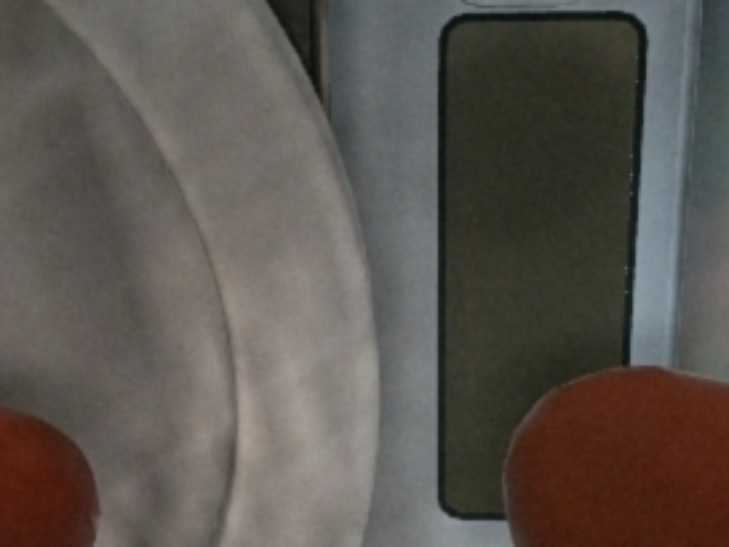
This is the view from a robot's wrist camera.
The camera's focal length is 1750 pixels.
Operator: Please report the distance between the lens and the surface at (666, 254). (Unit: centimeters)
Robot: ~13.5 cm
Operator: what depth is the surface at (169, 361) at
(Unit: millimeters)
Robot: ~127 mm
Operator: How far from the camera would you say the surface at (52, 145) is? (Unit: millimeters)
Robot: ~121 mm
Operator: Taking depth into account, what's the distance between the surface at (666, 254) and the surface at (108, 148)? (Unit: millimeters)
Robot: ~44 mm
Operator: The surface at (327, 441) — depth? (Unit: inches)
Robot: ~4.8 in
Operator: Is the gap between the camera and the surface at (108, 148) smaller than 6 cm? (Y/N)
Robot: N
